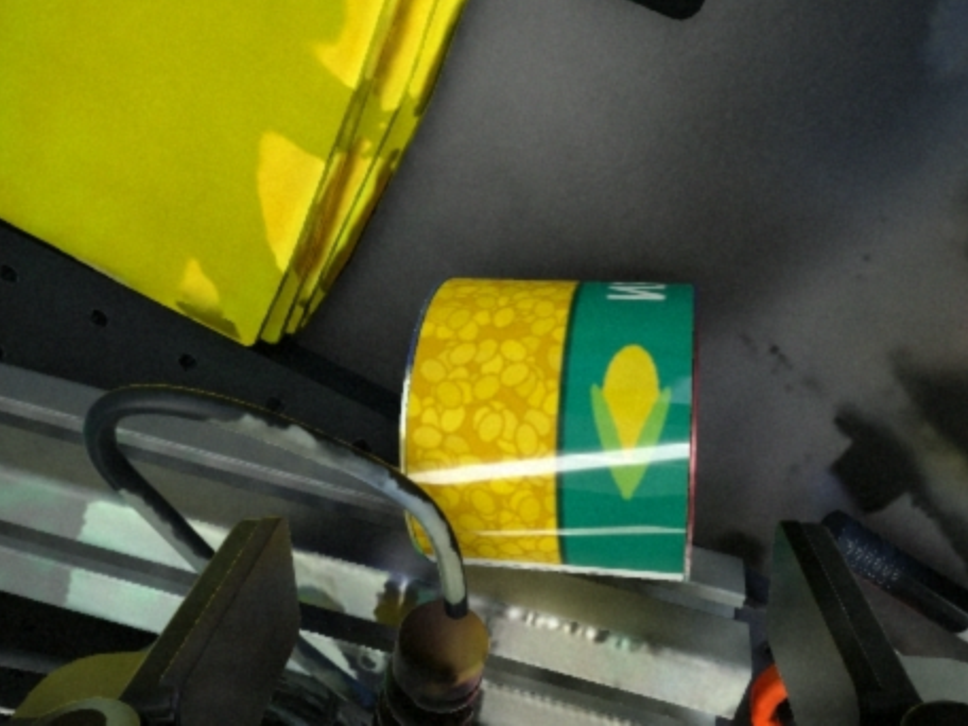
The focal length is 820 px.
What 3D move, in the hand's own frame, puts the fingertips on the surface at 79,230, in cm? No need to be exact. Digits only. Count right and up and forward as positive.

[-11, +4, +8]

